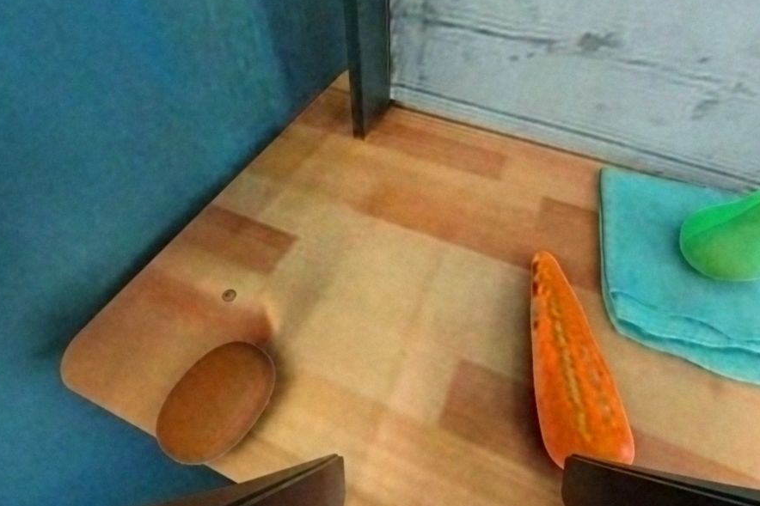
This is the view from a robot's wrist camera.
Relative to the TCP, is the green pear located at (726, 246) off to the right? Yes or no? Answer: yes
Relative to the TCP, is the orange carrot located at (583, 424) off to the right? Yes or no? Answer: yes
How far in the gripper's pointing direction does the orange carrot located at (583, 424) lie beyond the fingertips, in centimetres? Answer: Counting only the direction the gripper points, the orange carrot located at (583, 424) is ahead of the jaw tips by 3.6 cm.
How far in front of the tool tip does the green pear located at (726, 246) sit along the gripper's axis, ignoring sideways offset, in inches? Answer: Along the gripper's pointing direction, the green pear located at (726, 246) lies ahead of the fingertips by 3.6 in.
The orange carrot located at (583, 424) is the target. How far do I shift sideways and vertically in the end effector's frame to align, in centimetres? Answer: To line the gripper up with the orange carrot located at (583, 424) in its own frame, it should move 5.0 cm to the right and 2.2 cm down.
